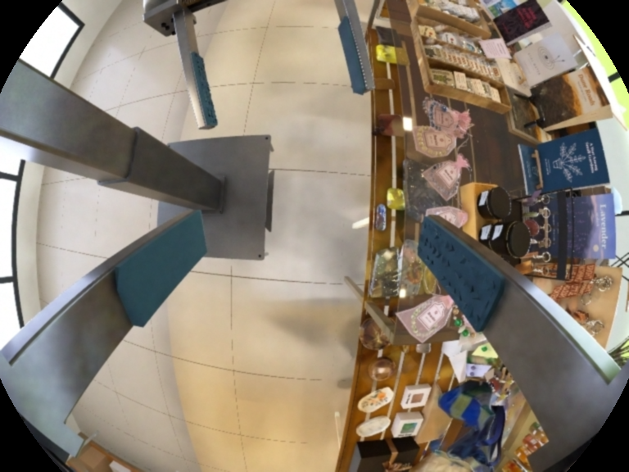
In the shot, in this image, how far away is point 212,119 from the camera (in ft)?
0.427

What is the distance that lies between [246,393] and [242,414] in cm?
21.0

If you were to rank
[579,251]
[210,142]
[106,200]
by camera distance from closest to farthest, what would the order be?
[579,251]
[210,142]
[106,200]

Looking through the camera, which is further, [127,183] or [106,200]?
[106,200]

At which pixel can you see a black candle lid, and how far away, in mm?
(522, 247), 315 mm

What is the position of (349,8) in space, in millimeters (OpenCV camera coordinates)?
(22, -143, 100)

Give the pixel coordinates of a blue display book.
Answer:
(557,155)

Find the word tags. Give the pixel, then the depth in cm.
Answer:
(559, 292), 33.8 cm

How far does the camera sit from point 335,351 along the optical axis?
1.287 m

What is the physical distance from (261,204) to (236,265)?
0.472 meters

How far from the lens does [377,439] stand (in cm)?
75.3

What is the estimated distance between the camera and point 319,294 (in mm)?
1292

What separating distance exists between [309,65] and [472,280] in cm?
170.8

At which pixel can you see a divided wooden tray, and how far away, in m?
(500, 87), 0.439 m

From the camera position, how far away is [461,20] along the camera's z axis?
39.6 cm

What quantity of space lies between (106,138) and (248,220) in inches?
27.66

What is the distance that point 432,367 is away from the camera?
760 mm

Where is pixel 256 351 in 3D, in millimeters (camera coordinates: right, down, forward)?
(-347, 696, 1285)

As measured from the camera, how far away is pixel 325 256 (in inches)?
51.01

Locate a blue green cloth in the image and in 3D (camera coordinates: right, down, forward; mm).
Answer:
(464, 397), at (519, 559, 571)

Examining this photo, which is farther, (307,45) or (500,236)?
(307,45)

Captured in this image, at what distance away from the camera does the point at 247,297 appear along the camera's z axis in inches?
50.79
